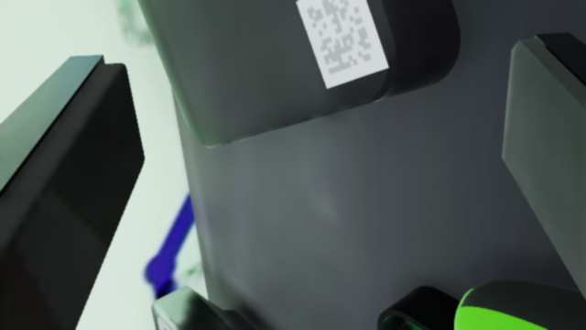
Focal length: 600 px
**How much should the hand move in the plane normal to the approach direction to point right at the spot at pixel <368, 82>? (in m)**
right: 0.013 m and down: 0.018 m

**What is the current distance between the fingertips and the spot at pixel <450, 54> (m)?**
0.063 m

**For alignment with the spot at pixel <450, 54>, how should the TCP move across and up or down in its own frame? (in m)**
right: 0.030 m and down: 0.013 m

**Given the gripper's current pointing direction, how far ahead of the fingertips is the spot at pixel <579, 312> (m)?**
0.026 m

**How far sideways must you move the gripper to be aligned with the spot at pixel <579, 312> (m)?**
right: 0.059 m

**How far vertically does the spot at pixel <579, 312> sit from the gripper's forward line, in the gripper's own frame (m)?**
down: 0.062 m

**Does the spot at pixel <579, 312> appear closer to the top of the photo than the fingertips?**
no

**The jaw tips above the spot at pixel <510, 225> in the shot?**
yes

